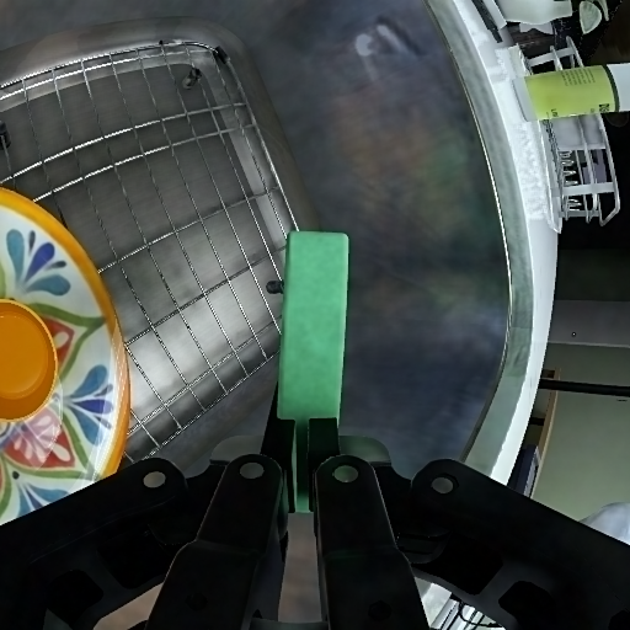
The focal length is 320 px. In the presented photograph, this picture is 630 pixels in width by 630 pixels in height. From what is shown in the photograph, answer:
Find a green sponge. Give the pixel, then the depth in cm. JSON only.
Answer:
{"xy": [313, 343], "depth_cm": 7.8}

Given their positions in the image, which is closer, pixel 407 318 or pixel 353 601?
pixel 353 601

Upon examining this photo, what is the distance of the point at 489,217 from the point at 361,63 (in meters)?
0.168

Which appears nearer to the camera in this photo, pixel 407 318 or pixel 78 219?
pixel 78 219

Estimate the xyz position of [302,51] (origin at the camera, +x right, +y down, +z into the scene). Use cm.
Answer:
(-1.2, -24.7, 22.8)

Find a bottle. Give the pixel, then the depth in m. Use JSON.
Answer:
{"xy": [588, 85], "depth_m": 0.200}

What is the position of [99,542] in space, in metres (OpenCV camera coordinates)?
(-0.038, 0.040, 0.037)

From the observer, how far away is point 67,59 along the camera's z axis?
6.01 inches

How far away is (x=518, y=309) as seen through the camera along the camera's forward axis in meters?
0.238

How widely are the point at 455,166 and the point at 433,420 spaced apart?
196 mm

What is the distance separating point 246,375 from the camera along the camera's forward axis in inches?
11.58

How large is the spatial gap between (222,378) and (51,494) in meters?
0.192

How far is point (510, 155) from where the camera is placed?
18.9 cm

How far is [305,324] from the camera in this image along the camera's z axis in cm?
7.8

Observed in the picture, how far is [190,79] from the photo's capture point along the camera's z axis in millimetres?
235

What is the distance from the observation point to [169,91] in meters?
0.237

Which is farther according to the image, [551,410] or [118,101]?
[551,410]

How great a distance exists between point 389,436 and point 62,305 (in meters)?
0.246

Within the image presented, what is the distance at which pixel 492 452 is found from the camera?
0.171 meters

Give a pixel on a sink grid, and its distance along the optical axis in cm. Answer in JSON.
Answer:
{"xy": [190, 81], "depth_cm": 23.7}
